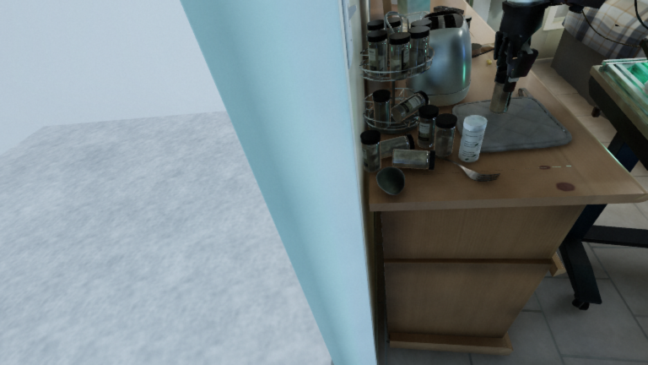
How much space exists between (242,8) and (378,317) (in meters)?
1.27

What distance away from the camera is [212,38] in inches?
11.14

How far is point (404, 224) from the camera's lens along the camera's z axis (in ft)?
2.25

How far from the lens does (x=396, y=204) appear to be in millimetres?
577

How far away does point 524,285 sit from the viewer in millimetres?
787

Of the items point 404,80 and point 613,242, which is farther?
point 613,242

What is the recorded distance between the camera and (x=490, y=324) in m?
0.98

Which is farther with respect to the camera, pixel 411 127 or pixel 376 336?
pixel 376 336

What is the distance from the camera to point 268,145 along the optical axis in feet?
1.20

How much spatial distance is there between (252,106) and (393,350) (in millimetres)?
1172

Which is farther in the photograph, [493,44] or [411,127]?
[493,44]

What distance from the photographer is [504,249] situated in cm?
71.0

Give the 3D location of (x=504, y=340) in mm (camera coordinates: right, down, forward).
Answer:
(657, 574, 1044)

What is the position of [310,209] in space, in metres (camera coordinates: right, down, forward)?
(-0.020, 0.042, 0.443)

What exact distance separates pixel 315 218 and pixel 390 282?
51.5 cm

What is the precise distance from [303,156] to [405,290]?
2.239 ft

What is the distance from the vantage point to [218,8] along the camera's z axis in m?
0.26
